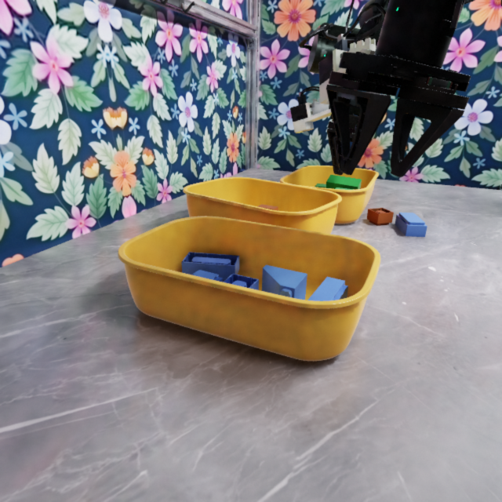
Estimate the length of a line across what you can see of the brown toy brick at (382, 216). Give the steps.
Actual size ≈ 4.4 cm
Edges: (367, 216), (392, 216)
Size in the image = 392 - 367 = 25 px
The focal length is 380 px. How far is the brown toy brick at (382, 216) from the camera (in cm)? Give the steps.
Depth = focal length · actual size / size in the image = 380 · 4.4 / 25 = 66.9 cm
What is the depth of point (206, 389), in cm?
28.7
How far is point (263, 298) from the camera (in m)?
0.289
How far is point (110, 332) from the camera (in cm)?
35.3
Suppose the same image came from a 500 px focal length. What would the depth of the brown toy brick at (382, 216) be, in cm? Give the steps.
Depth = focal length · actual size / size in the image = 500 · 4.4 / 25 = 88.0 cm
